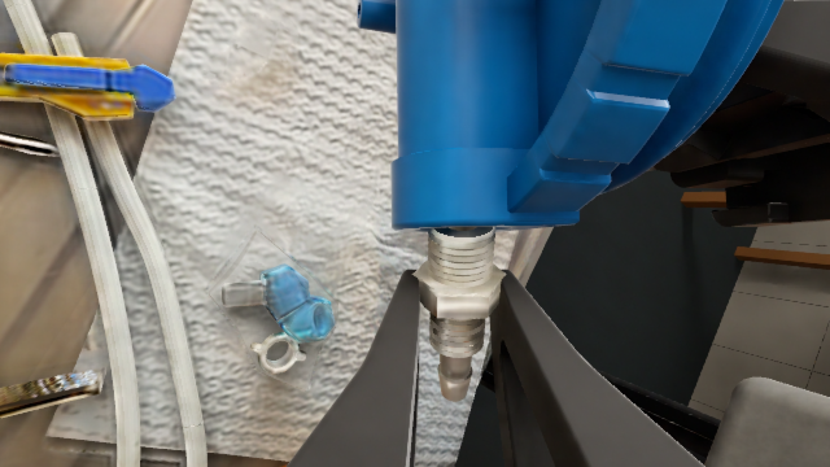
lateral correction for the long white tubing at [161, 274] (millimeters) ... left: 121
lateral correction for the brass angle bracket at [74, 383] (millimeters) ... left: 148
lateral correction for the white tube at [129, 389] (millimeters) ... left: 131
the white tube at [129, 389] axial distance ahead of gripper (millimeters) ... 32
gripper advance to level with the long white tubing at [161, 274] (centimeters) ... 7.1
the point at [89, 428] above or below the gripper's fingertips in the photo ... below
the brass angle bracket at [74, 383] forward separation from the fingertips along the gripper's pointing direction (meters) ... 0.030
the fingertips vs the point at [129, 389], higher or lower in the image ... higher
